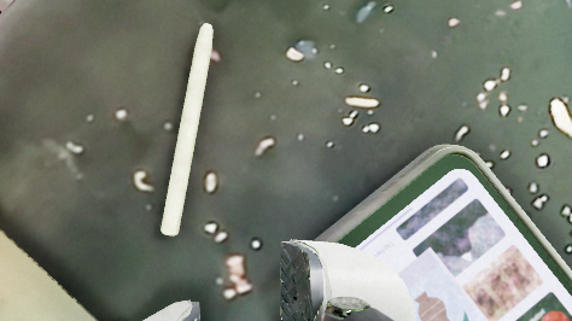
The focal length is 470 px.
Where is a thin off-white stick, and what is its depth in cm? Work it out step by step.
Position in the image: (199, 85)
Edges: (168, 235), (207, 24)
Size in pixels = sqrt((207 - 168)**2 + (235 - 24)**2) = 215 px
Real size ~ 7.1 cm
Depth = focal length * real size / size in pixels = 470 * 7.1 / 215 = 15.5 cm
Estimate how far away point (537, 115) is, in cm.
16.5
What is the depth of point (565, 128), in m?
0.164
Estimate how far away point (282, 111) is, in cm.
16.4
